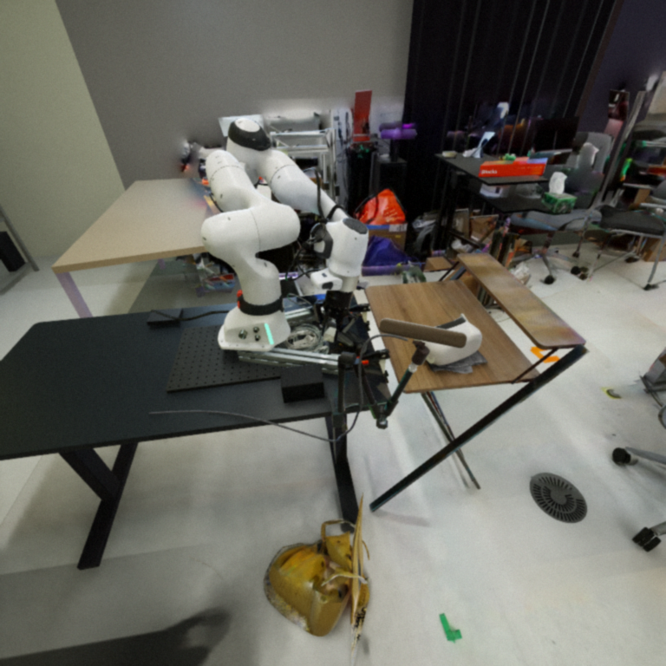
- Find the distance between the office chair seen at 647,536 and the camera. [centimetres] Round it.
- The office chair seen at 647,536 has a depth from the camera of 129 cm.
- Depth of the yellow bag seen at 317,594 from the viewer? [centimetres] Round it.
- The depth of the yellow bag seen at 317,594 is 110 cm.
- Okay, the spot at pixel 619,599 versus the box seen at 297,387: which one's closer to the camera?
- Between the box seen at 297,387 and the spot at pixel 619,599, the nearer to the camera turns out to be the box seen at 297,387.
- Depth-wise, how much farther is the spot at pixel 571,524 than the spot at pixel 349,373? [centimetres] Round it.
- From the camera, the spot at pixel 571,524 is more distant than the spot at pixel 349,373 by 35 cm.
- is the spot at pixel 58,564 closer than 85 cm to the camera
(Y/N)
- N
